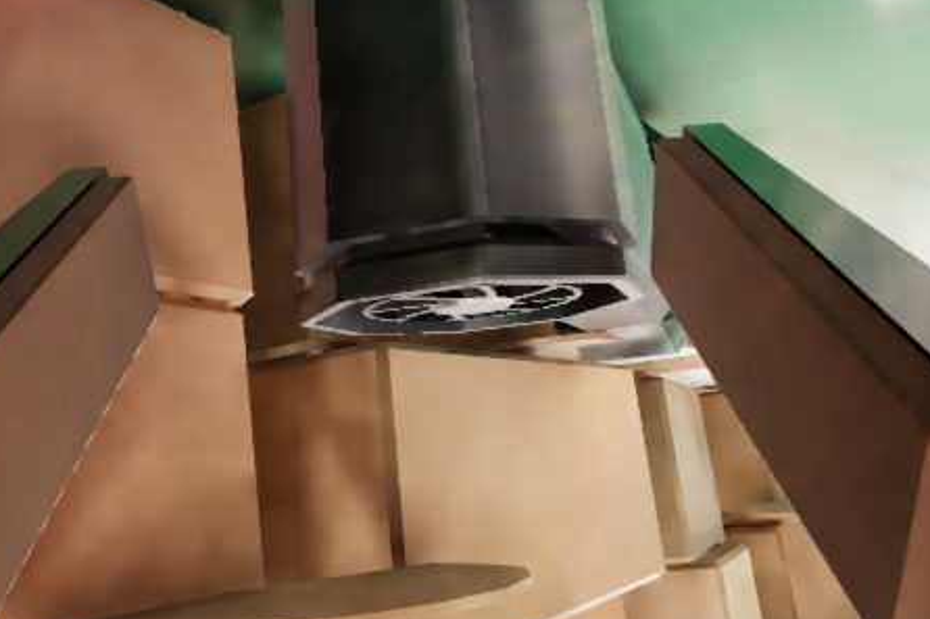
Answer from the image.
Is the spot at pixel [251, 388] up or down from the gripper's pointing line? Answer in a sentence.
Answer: Move down.
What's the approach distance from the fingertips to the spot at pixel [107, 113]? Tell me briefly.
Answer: Estimated 0.055 m.
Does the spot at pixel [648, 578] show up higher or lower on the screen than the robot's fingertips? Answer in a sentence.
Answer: In the picture, the spot at pixel [648, 578] appears lower than the robot's fingertips.
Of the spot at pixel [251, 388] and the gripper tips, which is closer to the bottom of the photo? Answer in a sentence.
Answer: The spot at pixel [251, 388] is nearer the bottom of the photo than the gripper tips.
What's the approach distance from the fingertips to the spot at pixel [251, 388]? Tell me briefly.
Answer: Estimated 0.079 m.
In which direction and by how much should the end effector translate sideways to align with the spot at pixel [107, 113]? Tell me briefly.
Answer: Probably 0.047 m left.
